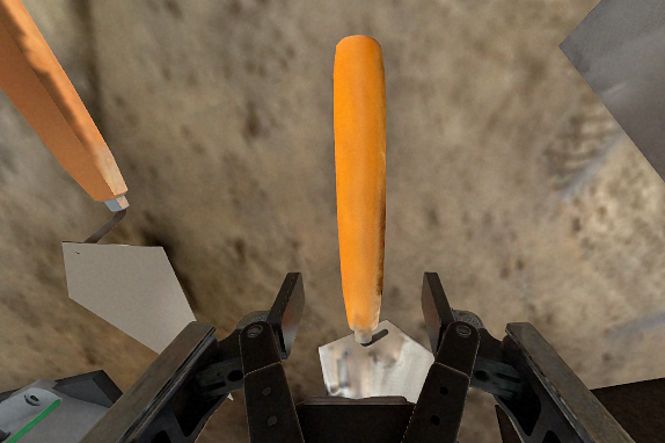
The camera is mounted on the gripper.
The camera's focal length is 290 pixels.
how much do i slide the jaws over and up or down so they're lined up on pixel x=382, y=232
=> right by 1.1 cm, up by 1.9 cm
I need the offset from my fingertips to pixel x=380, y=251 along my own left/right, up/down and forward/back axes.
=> right by 1.0 cm, up by 0.9 cm, forward by 1.5 cm
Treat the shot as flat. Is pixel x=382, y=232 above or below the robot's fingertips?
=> above
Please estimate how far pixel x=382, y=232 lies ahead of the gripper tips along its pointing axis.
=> around 2.0 cm
